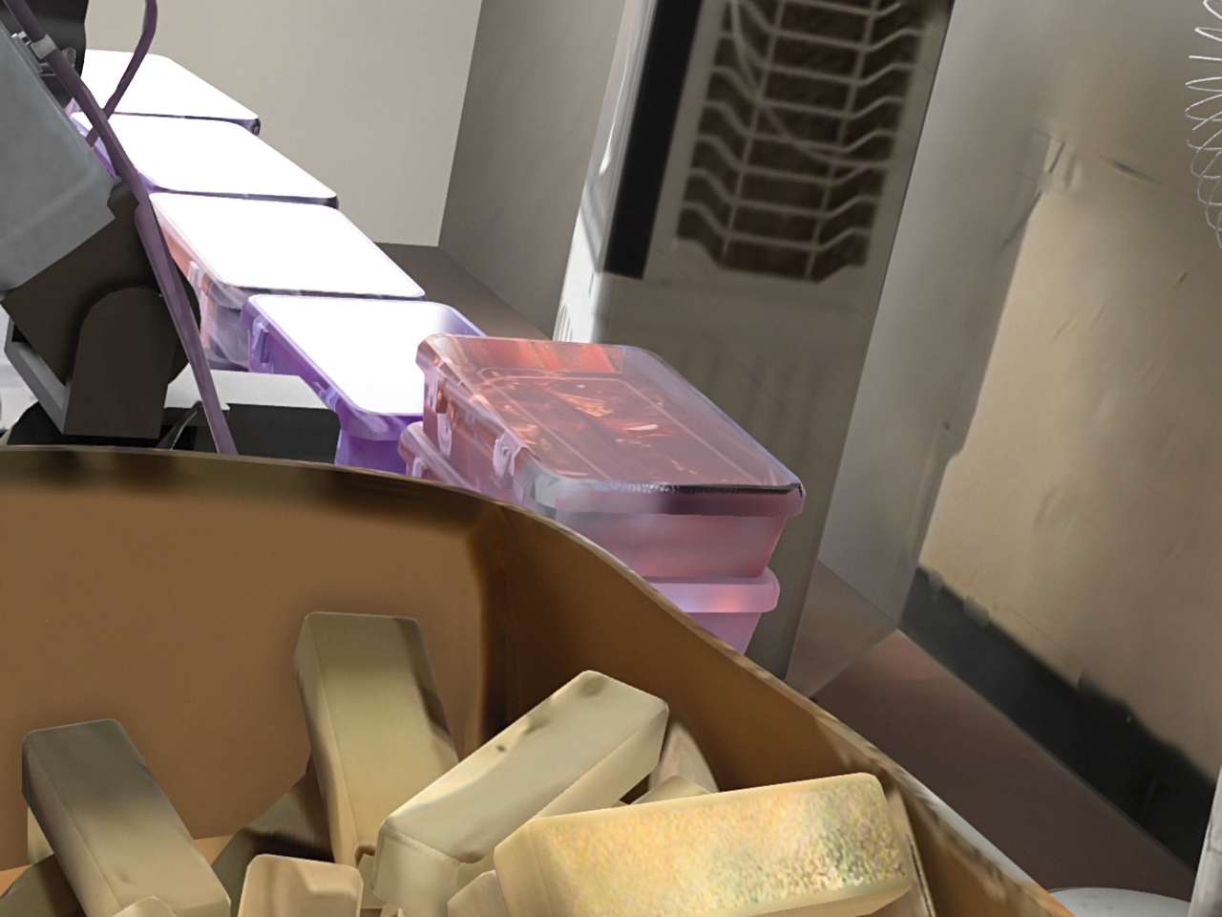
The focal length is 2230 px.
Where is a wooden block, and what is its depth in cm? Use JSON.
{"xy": [106, 799], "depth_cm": 64.0}
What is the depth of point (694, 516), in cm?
86.1
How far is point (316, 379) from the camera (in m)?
1.012
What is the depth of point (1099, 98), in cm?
268.1
